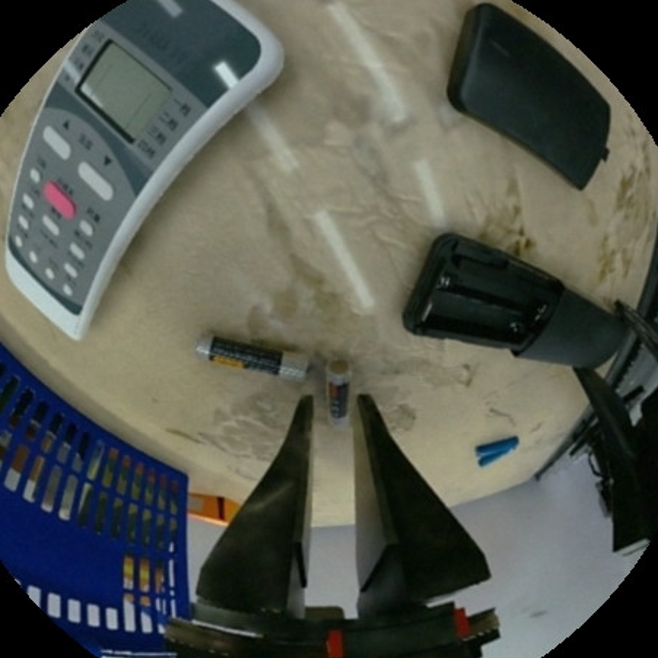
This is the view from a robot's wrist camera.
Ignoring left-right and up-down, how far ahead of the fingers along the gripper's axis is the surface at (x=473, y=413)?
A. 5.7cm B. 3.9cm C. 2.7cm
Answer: C
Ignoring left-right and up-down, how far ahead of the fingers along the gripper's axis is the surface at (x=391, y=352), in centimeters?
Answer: 1.1cm
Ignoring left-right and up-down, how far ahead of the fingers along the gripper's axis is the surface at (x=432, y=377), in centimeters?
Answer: 1.6cm
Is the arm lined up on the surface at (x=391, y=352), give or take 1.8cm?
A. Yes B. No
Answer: B
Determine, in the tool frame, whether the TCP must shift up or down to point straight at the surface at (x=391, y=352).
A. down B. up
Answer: B
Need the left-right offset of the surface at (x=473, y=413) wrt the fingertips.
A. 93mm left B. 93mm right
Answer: B
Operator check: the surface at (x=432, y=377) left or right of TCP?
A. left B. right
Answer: B
